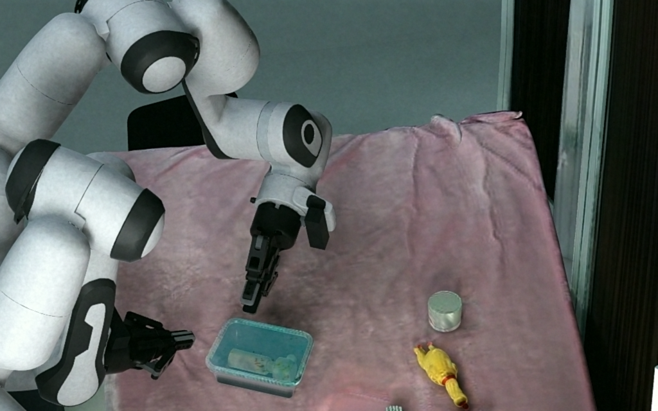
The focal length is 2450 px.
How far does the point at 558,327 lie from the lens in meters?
3.869

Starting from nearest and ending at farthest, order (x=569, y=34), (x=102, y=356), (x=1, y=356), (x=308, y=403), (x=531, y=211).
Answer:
(x=1, y=356)
(x=102, y=356)
(x=308, y=403)
(x=531, y=211)
(x=569, y=34)

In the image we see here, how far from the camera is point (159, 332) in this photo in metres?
3.779

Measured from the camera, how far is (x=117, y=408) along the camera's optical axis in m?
3.764

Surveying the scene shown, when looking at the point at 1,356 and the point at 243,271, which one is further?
the point at 243,271

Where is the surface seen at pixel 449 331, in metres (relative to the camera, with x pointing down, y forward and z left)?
(0.198, 3.866, -0.190)

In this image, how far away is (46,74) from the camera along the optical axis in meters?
3.508

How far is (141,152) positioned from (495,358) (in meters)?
0.775

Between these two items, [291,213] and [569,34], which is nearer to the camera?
[291,213]

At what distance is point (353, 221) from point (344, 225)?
0.018m

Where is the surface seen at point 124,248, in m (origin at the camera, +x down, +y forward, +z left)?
(0.057, 3.230, 0.269)

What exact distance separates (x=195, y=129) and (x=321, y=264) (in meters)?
0.794

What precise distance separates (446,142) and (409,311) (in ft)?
1.370

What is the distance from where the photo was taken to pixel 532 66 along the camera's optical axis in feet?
15.984

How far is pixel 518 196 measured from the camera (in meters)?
4.105

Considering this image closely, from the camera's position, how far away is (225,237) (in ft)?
13.260

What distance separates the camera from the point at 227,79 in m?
3.663
